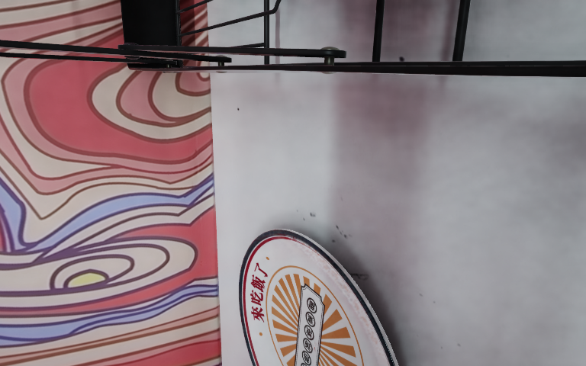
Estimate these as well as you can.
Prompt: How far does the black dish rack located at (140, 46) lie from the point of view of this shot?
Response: 0.166 metres from the camera.

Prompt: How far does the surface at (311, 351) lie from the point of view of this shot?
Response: 0.264 metres from the camera.

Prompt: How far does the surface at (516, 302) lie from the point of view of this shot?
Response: 0.148 metres from the camera.

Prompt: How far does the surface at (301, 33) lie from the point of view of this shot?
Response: 0.231 metres from the camera.

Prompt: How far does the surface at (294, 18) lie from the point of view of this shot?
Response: 0.235 metres from the camera.

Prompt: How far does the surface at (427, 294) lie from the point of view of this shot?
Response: 0.183 metres from the camera.

